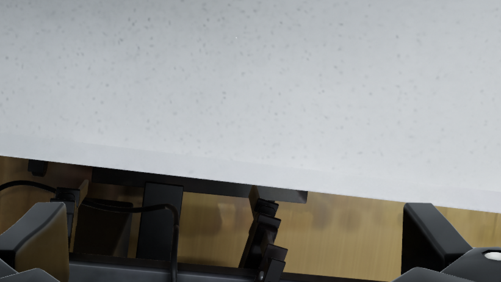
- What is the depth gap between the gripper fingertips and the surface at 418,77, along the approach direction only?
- Around 0.410m forward.
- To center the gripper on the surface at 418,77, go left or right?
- I'd say right.
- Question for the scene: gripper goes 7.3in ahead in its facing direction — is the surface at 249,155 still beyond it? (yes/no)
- yes
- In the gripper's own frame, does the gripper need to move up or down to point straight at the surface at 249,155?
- You'd move down.
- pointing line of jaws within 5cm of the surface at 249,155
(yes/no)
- no
